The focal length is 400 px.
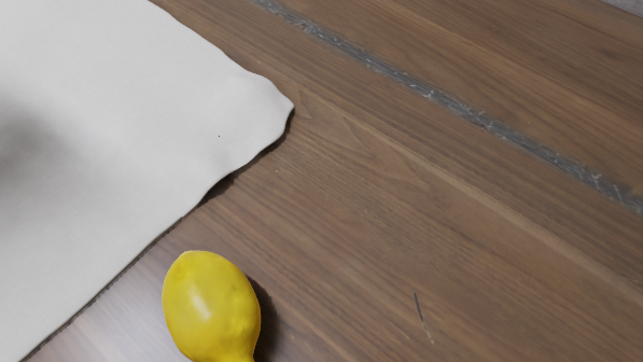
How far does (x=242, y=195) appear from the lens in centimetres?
34.8

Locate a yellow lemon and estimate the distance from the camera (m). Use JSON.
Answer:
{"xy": [203, 300], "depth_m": 0.242}

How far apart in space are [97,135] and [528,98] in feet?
1.37

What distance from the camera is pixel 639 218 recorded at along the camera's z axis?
34.3cm

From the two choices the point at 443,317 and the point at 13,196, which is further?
the point at 13,196

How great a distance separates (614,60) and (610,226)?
214 millimetres

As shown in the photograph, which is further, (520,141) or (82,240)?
(520,141)

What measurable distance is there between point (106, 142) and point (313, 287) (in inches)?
8.91

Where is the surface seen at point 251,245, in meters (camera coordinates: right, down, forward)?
(-0.057, 0.052, 0.324)

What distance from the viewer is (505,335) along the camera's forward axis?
0.29 metres

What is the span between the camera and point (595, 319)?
29.7 cm

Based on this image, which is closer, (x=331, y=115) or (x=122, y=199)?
(x=122, y=199)

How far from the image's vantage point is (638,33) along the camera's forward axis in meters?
0.47

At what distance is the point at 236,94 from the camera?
384 millimetres

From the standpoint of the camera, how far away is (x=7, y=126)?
1.242 ft

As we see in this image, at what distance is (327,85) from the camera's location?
418mm

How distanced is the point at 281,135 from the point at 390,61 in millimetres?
153

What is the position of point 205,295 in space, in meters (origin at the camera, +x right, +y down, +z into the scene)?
(-0.071, 0.070, 0.244)
